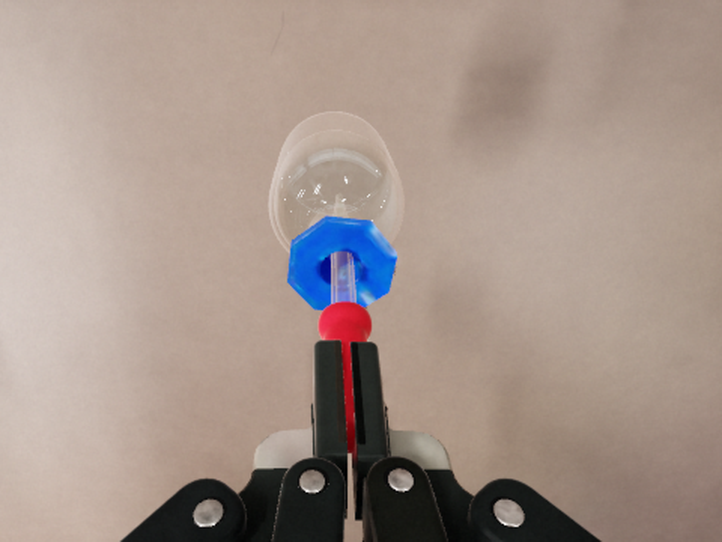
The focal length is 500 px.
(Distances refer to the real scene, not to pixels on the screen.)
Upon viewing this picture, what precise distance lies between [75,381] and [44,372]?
21 millimetres

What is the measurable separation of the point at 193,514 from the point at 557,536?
0.200 feet

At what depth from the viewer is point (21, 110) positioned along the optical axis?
0.229 meters

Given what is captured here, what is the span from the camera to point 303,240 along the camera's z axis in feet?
0.525

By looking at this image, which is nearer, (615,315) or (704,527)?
(615,315)

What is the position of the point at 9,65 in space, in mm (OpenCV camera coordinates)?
(-163, -95, 218)

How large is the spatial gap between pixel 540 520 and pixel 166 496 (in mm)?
388

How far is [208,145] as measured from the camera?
245 millimetres

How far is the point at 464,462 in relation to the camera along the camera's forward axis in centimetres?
39.3

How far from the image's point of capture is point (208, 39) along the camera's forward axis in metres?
0.220

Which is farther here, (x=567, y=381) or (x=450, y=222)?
(x=567, y=381)

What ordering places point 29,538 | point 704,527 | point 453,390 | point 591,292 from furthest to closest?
point 704,527 → point 29,538 → point 453,390 → point 591,292

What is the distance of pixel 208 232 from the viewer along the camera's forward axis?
27.1 centimetres

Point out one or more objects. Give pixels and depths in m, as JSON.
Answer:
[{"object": "clear bottle", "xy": [357, 216], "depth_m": 0.183}]

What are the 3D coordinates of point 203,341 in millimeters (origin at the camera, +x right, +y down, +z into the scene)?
(-101, 45, 312)

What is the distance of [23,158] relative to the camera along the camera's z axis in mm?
241

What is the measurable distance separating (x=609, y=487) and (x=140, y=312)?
0.388 m

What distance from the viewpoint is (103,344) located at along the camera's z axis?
30.7cm
